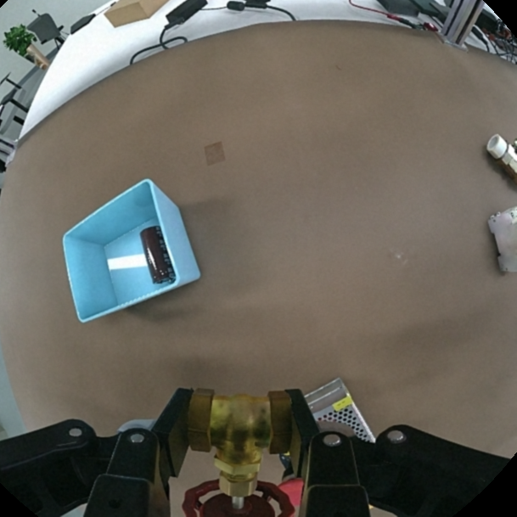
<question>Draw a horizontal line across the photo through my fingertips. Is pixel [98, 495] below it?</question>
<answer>Yes.</answer>
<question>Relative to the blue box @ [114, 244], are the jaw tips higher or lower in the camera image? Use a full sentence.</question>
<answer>In the camera image, the jaw tips appear lower than the blue box @ [114, 244].</answer>
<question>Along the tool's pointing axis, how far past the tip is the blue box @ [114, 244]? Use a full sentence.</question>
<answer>Looking down the gripper's axis, the fingertips are behind the blue box by 184 mm.</answer>
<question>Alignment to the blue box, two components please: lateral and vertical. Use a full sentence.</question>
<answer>Getting the TCP in line with the blue box takes 176 mm left and 102 mm up.</answer>
